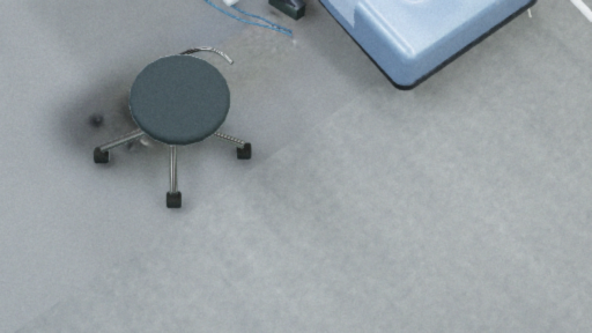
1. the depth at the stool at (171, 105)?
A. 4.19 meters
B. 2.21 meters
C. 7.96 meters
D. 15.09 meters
A.
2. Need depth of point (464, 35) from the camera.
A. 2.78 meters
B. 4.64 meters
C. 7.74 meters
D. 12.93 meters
B.
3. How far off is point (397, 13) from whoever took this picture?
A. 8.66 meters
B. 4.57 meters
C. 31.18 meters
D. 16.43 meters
B.
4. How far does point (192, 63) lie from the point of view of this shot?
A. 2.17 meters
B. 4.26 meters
B.
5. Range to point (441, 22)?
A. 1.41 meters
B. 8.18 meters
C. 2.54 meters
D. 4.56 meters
D.
